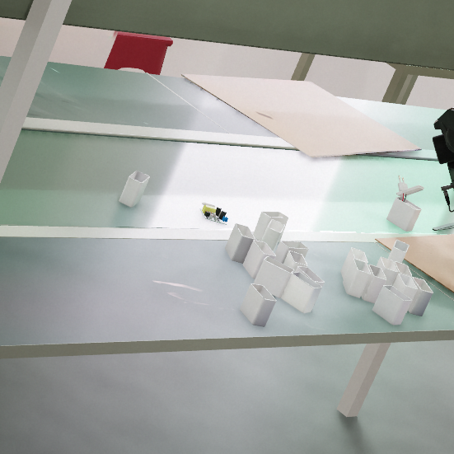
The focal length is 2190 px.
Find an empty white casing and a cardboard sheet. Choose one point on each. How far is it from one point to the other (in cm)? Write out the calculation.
Empty white casing: at (269, 278), depth ≈ 413.3 cm
Cardboard sheet: at (338, 128), depth ≈ 534.0 cm
Difference across the image ≈ 36.2 cm
Depth difference = 534.0 − 413.3 = 120.7 cm
Straight-line distance = √(difference across the image² + depth difference²) = √(36.2² + 120.7²) = 126.0 cm
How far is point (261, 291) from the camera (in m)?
4.00
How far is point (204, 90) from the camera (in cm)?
518.8
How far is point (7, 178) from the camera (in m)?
4.15
